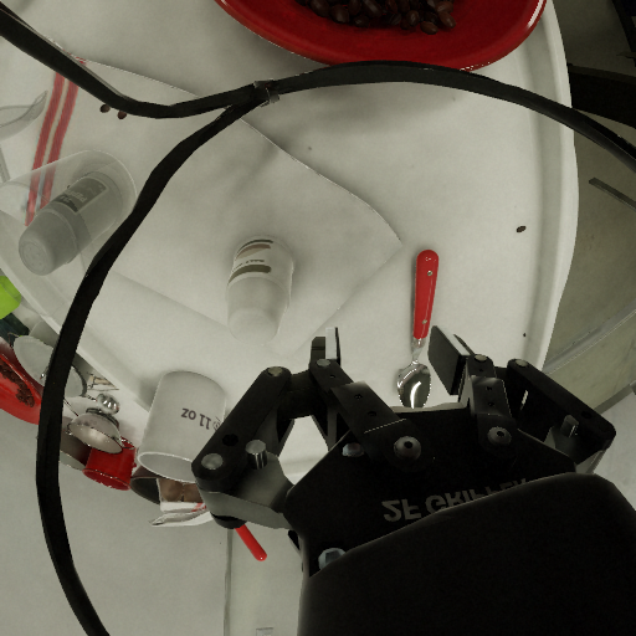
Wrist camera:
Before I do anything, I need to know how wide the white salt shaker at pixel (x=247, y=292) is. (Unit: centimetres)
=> It's about 3.7 centimetres across.
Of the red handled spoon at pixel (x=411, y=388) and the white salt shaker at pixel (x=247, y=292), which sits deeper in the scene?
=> the red handled spoon
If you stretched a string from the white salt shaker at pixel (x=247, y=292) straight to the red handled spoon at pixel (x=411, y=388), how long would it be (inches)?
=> Around 9.0 inches.
